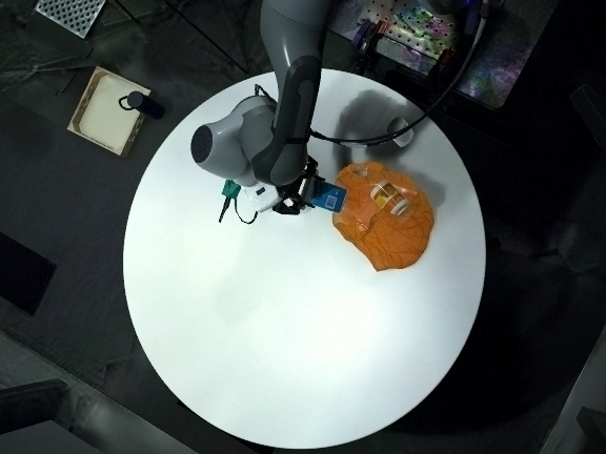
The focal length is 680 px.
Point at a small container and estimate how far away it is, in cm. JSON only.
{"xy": [314, 191], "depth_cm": 148.0}
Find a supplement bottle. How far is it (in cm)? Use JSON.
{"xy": [386, 192], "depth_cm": 151.5}
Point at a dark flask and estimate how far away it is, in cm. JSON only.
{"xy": [134, 100], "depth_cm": 268.9}
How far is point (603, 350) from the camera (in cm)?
241.8
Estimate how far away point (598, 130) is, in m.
1.202
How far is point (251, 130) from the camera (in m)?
1.194
